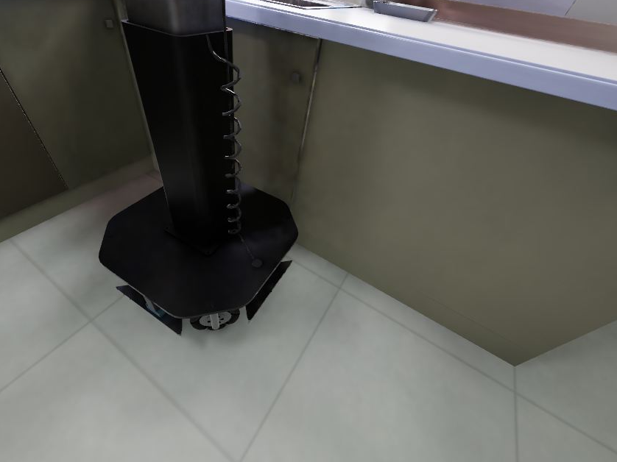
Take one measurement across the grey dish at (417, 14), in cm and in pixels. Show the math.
Physical size ≈ 18.2 cm
Opposite edges: (374, 6), (433, 16)
Size in pixels = √((433 − 374)² + (16 − 6)²) = 60 px
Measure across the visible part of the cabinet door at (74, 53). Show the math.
Physical size ≈ 42.1 cm
Opposite edges: (11, 90), (119, 29)
Size in pixels = √((119 − 11)² + (90 − 29)²) = 124 px
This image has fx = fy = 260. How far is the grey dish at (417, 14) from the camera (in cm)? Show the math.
Depth = focal length × physical size ÷ size in pixels = 260 × 18.2 ÷ 60 = 78.9 cm
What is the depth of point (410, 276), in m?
0.906
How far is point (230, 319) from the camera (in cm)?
82.2
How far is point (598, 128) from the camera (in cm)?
48.3
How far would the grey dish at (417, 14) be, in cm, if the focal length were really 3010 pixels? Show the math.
Depth = focal length × physical size ÷ size in pixels = 3010 × 18.2 ÷ 60 = 913.0 cm
